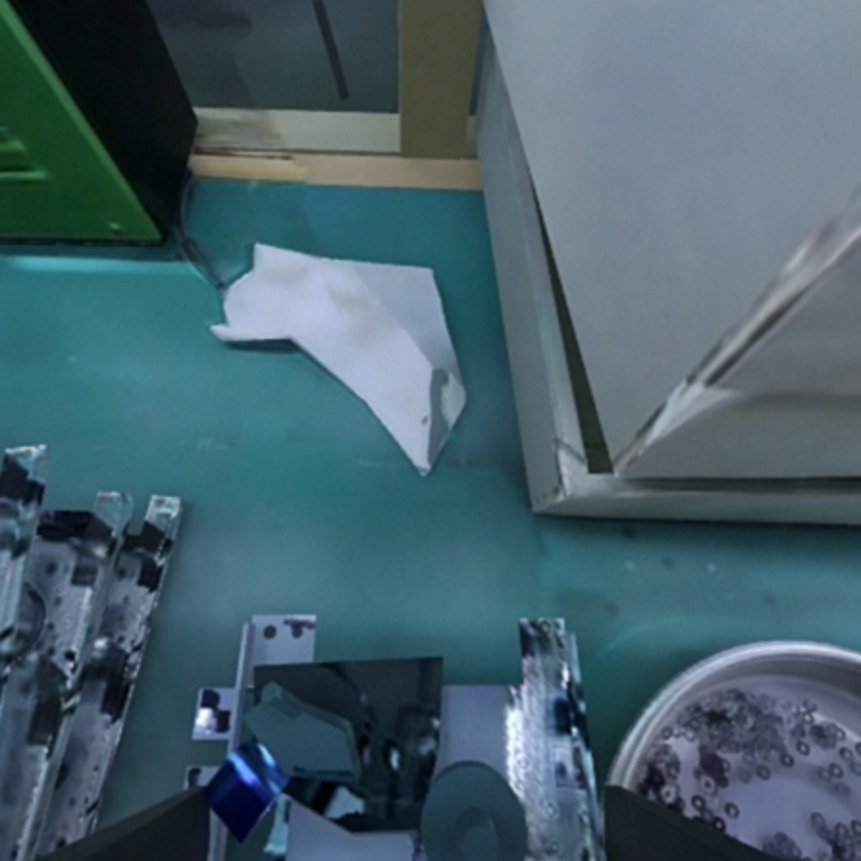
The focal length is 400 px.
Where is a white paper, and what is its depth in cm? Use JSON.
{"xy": [370, 305], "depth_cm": 17.4}
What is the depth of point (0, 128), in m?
0.143
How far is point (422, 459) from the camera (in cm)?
15.5
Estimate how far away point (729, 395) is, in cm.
6.5
